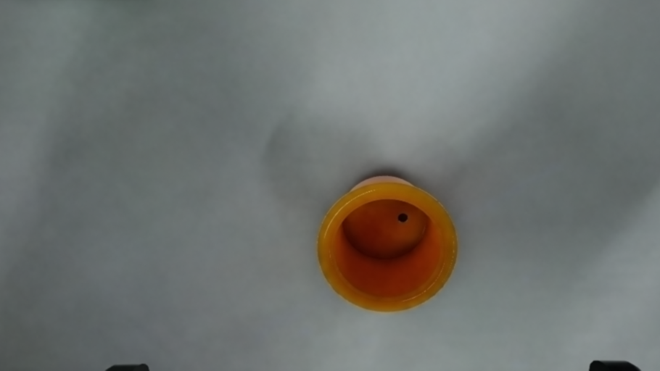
Prompt: By how much should the gripper move forward to bring its tips level with the small orange container at (x=380, y=256)? A rough figure will do.
Response: 7 cm

Prompt: By how much should the gripper move forward to bring its tips level with point (x=265, y=46)? A rough figure will do.
Response: 7 cm

Prompt: By how much should the gripper move forward to bring its tips level with point (x=620, y=164)? A rough figure will do.
Response: 7 cm

